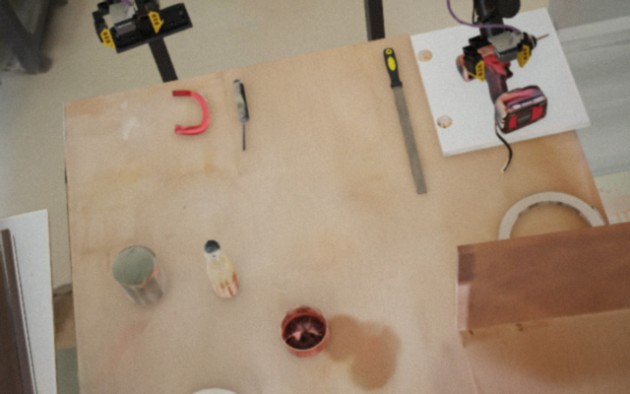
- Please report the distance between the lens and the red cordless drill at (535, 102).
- 2.39 meters
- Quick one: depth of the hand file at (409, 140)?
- 2.49 meters
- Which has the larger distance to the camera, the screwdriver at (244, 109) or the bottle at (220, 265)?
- the screwdriver
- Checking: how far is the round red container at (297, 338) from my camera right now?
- 2.26 meters
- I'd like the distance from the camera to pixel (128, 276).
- 2.27 meters
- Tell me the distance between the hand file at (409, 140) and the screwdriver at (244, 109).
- 0.41 meters
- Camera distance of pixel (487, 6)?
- 2.30 meters
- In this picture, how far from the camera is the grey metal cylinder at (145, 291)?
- 2.29 meters
